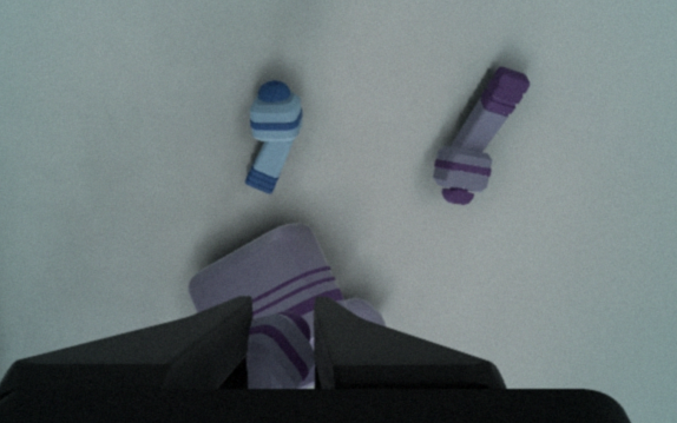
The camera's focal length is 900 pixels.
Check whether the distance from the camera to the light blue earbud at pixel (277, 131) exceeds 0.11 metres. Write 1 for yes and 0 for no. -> 1
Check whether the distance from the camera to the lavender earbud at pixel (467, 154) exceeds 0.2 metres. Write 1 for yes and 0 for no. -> 1
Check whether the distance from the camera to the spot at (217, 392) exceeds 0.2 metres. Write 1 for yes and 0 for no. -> 0
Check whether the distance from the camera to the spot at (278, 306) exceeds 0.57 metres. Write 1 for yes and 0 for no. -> 0
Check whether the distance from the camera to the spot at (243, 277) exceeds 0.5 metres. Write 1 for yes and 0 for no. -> 0
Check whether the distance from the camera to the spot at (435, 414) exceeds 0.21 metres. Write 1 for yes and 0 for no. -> 0
